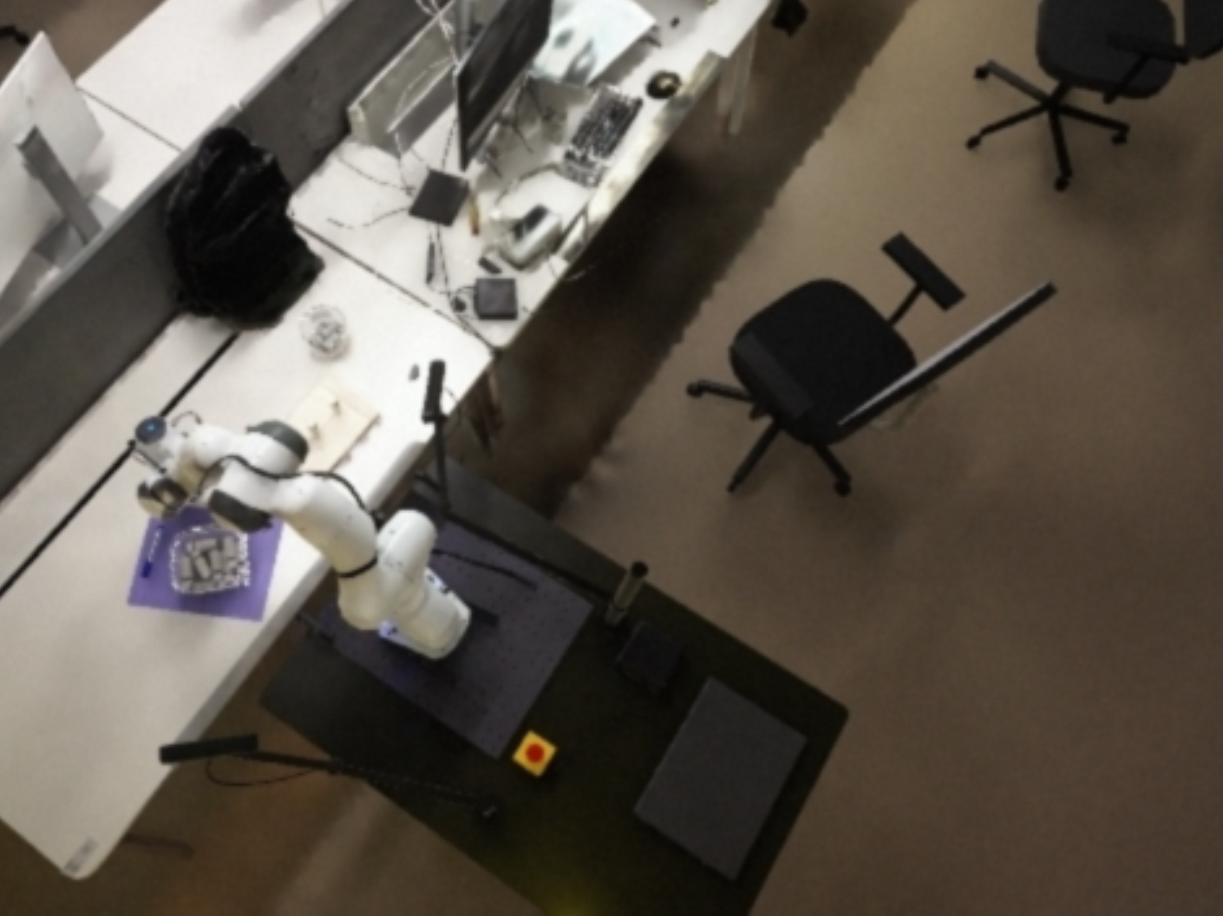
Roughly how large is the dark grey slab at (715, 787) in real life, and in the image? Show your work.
Real size ≈ 35.1 cm
Opposite edges: (682, 848), (761, 708)
Apparent size = √((761 − 682)² + (848 − 708)²) = 161 px
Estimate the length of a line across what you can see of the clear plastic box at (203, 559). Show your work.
Real size ≈ 18.4 cm
Opposite edges: (169, 559), (249, 559)
Apparent size = 249 − 169 = 80 px
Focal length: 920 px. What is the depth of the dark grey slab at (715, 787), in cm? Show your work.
Depth = focal length × real size / apparent size = 920 × 35.1 / 161 = 200.6 cm
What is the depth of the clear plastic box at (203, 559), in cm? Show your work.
Depth = focal length × real size / apparent size = 920 × 18.4 / 80 = 211.6 cm
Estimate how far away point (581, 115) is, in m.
2.782
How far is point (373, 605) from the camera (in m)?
1.760
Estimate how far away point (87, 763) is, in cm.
206.4
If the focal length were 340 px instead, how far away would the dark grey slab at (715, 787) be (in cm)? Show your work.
Depth = focal length × real size / apparent size = 340 × 35.1 / 161 = 74.1 cm
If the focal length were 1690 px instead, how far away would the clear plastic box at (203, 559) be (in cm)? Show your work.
Depth = focal length × real size / apparent size = 1690 × 18.4 / 80 = 388.7 cm
